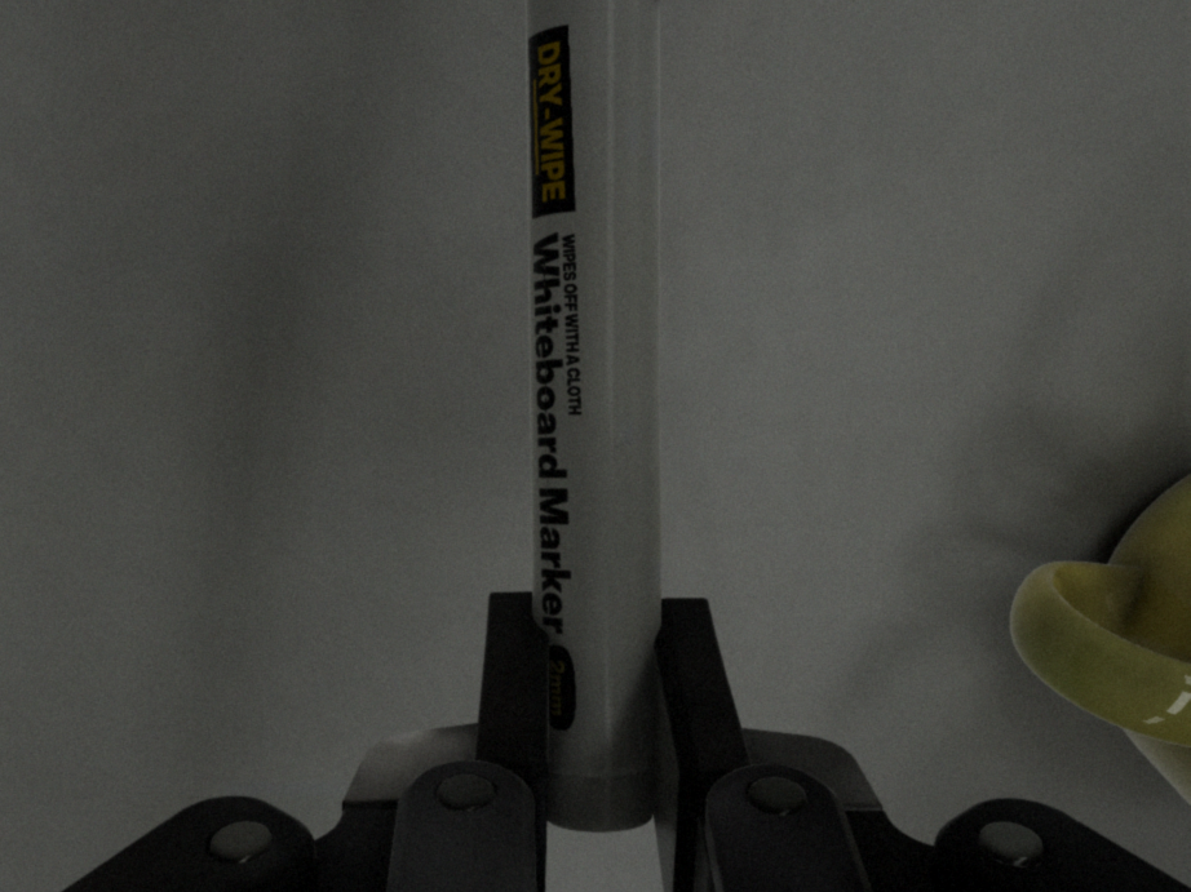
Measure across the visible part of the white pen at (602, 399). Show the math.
Actual span ≈ 1.4 cm
Edges: (529, 400), (660, 399)
Span in the image = √((660 - 529)² + (400 - 399)²) = 131 px
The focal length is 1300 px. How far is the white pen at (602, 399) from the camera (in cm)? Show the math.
Distance from the camera = focal length · actual span / span in the image = 1300 · 1.4 / 131 = 13.9 cm
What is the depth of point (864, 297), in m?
0.288
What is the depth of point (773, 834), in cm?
10.8
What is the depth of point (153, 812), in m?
0.331
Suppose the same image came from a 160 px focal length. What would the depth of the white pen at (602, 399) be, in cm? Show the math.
Distance from the camera = focal length · actual span / span in the image = 160 · 1.4 / 131 = 1.7 cm
